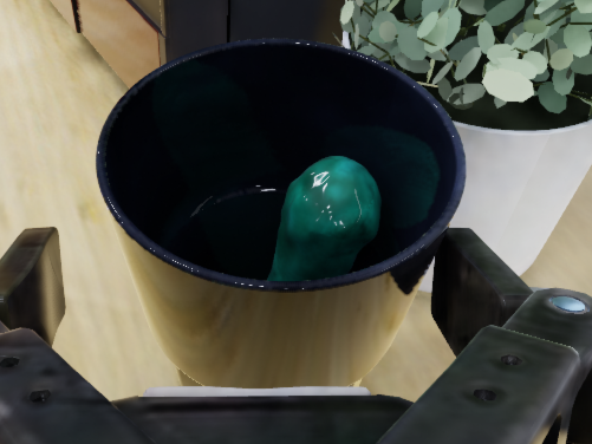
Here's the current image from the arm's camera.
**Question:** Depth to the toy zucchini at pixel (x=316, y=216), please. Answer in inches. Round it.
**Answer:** ~6 in.

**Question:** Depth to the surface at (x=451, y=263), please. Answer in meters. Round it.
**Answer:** ~0.14 m.

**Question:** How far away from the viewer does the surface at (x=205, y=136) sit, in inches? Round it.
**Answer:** ~7 in.

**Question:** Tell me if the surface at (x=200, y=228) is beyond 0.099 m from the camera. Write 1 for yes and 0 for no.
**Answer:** 1

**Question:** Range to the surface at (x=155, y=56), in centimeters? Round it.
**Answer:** ~27 cm.

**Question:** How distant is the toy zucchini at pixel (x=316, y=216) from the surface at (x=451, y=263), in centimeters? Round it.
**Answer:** ~4 cm.

